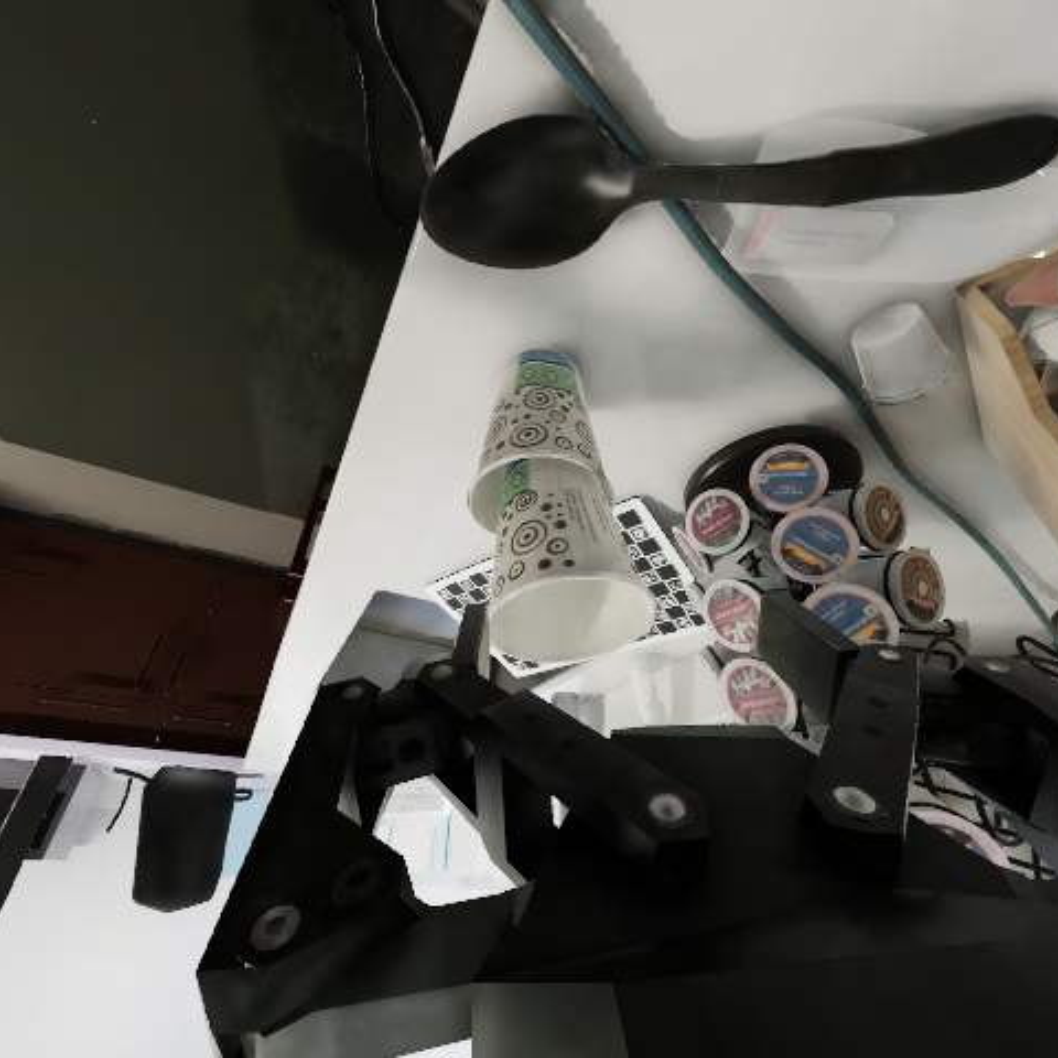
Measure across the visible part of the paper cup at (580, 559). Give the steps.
Real size ≈ 7.0 cm
Endpoints: (494, 559), (632, 559)
Apparent size = 632 - 494 = 138 px
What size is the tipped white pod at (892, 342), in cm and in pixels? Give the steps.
Real size ≈ 6.1 cm
Endpoints: (877, 311), (921, 398)
Apparent size = √((921 - 877)² + (398 - 311)²) = 97 px
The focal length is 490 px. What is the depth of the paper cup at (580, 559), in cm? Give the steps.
Distance from the camera = focal length × real size / apparent size = 490 × 7.0 / 138 = 24.9 cm
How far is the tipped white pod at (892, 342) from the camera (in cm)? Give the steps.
Distance from the camera = focal length × real size / apparent size = 490 × 6.1 / 97 = 30.8 cm
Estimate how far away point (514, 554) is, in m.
0.24
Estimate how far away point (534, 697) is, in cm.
9.3
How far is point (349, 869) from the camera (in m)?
0.06
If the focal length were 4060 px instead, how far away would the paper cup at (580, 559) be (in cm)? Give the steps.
Distance from the camera = focal length × real size / apparent size = 4060 × 7.0 / 138 = 205.9 cm
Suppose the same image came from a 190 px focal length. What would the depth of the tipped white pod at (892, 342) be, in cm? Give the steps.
Distance from the camera = focal length × real size / apparent size = 190 × 6.1 / 97 = 11.9 cm
